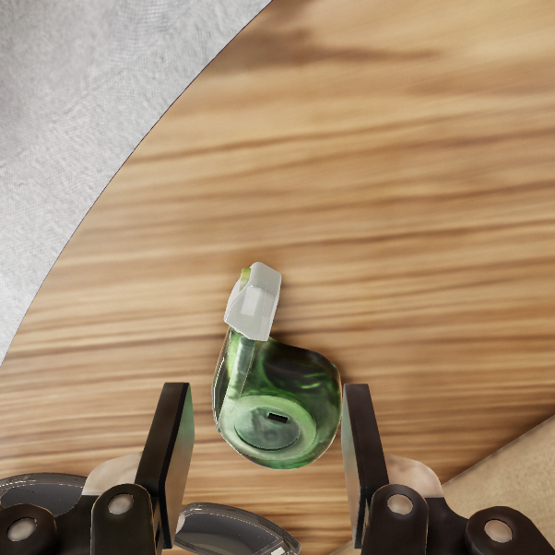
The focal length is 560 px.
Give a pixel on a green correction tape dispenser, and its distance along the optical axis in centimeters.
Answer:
(260,380), 17.7 centimeters

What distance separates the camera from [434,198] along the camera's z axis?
0.14 metres

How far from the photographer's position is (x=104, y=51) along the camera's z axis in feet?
1.98

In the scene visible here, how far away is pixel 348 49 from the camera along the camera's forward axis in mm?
124

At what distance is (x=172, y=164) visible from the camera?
0.14 meters

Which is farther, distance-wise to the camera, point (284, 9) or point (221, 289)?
point (221, 289)

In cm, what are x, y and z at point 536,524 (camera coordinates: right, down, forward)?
(7.9, 7.6, 17.0)

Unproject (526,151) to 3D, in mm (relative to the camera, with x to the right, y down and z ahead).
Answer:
(60, -31, 135)

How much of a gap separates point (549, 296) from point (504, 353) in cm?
2.4

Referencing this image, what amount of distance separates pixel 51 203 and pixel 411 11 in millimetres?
685

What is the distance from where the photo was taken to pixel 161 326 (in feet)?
0.58

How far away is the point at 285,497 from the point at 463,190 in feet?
0.49

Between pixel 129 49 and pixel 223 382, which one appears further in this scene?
pixel 129 49

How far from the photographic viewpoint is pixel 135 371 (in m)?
0.19

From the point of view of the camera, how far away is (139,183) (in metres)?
0.15

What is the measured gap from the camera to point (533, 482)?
17.9 centimetres

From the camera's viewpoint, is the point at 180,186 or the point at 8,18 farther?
the point at 8,18

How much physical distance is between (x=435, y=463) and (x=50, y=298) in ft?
0.49
